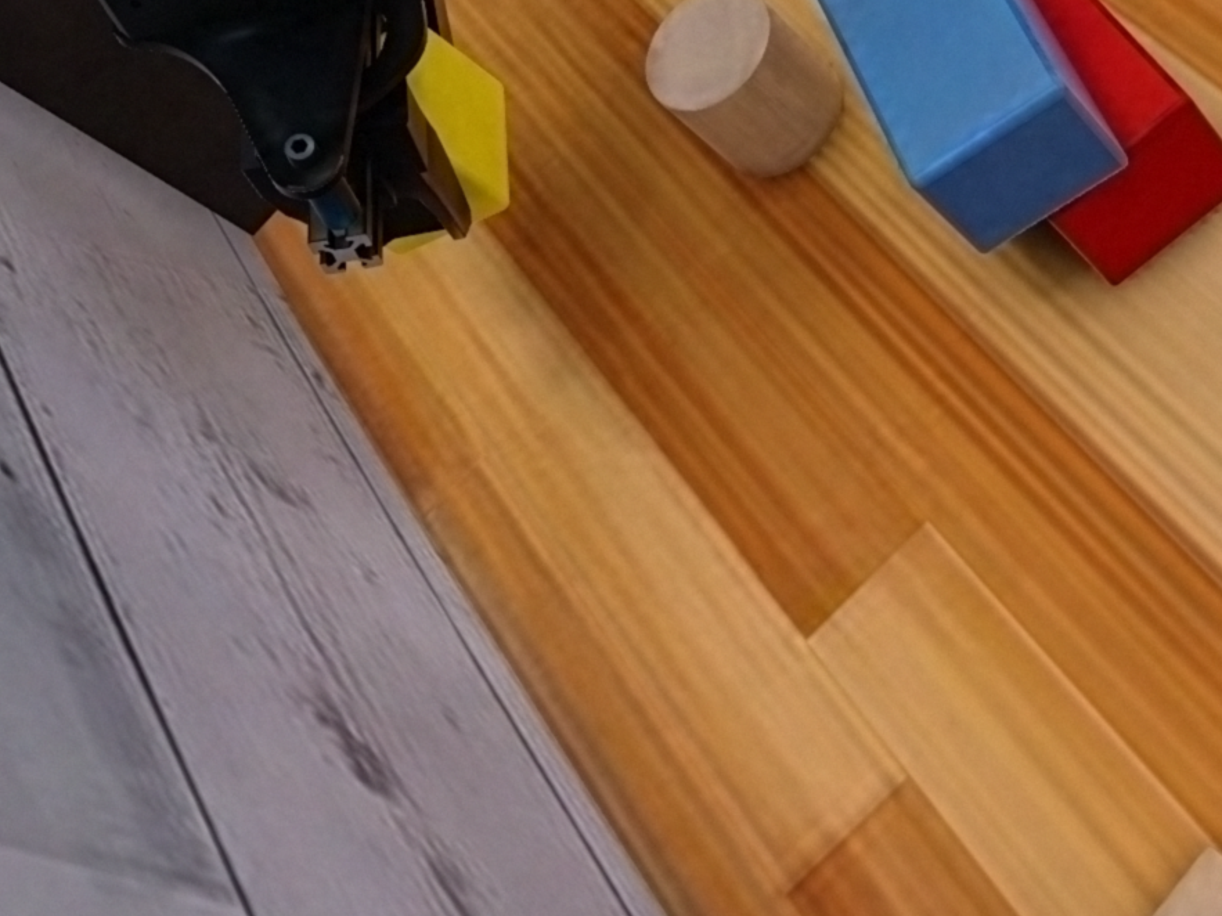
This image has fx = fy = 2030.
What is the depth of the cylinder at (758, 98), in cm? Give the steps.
Actual size ~ 4.0 cm
Endpoints: (671, 11), (815, 154)
Size in pixels = sqrt((815 - 671)**2 + (154 - 11)**2) = 203 px
Distance = focal length * actual size / size in pixels = 2030 * 4.0 / 203 = 40.0 cm
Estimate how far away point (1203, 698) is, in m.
0.32
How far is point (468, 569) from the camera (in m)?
0.41
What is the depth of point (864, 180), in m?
0.40
